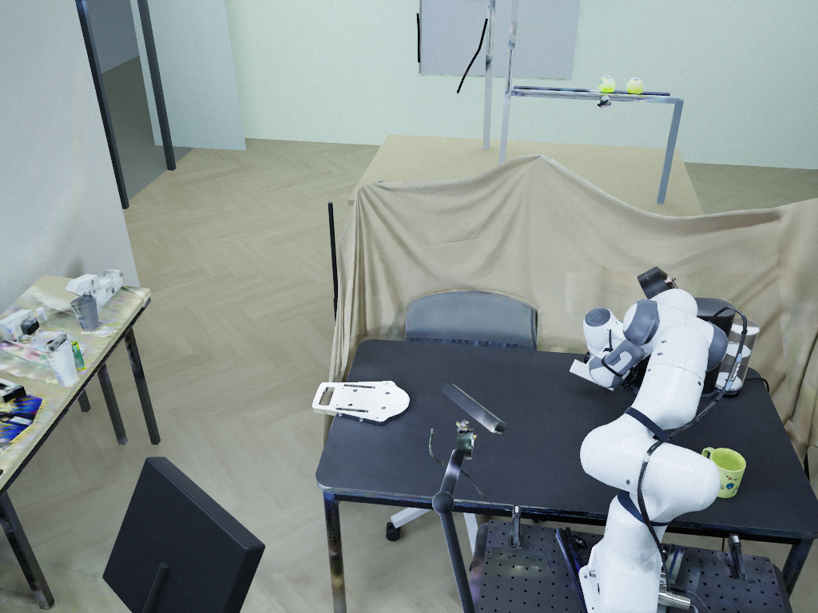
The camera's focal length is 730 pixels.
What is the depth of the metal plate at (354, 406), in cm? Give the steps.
Real size ~ 29.0 cm
Edges: (312, 403), (409, 403)
Apparent size = 409 - 312 = 97 px
Depth = focal length * real size / apparent size = 730 * 29.0 / 97 = 218.2 cm
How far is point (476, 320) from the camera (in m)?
2.611
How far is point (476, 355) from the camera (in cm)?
240.3
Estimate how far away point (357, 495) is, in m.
1.908
